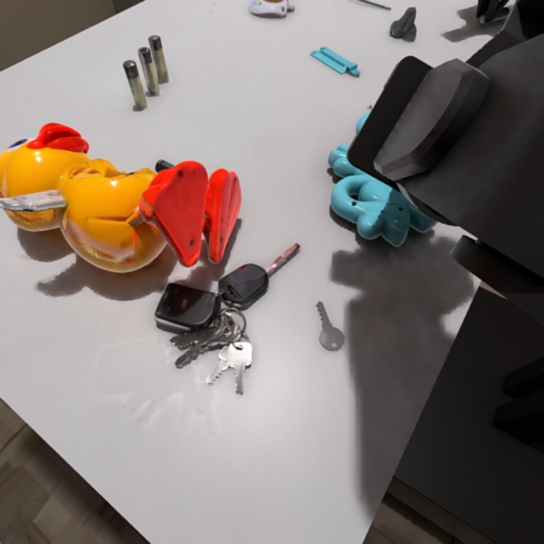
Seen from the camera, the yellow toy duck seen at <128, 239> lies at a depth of 0.257 m.
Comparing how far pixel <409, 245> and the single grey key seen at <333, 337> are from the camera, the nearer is the single grey key seen at <333, 337>.
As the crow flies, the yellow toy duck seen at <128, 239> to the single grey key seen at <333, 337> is 0.168 m.
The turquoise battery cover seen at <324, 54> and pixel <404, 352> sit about 0.419 m from each other.
